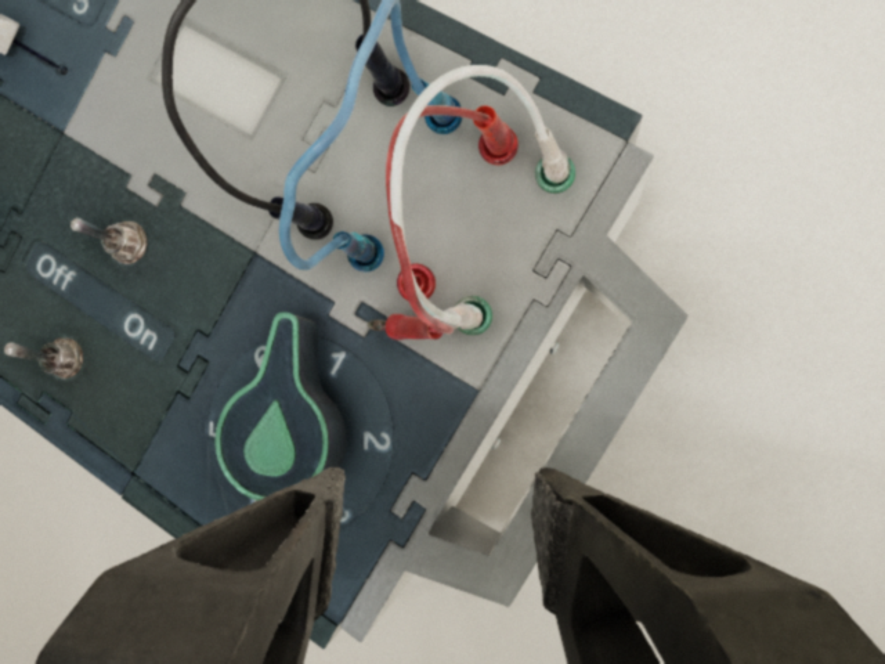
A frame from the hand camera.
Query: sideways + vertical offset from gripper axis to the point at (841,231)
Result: Correction is 17.8 cm to the right and 2.4 cm up.
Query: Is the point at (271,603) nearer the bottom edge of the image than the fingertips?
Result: Yes.
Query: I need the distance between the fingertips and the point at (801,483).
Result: About 22.1 cm straight-line.
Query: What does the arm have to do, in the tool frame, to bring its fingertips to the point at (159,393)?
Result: The hand-frame displacement from the fingertips to the point at (159,393) is 10.6 cm to the left, 2.9 cm down and 12.2 cm forward.
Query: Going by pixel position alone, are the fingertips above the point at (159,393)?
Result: No.
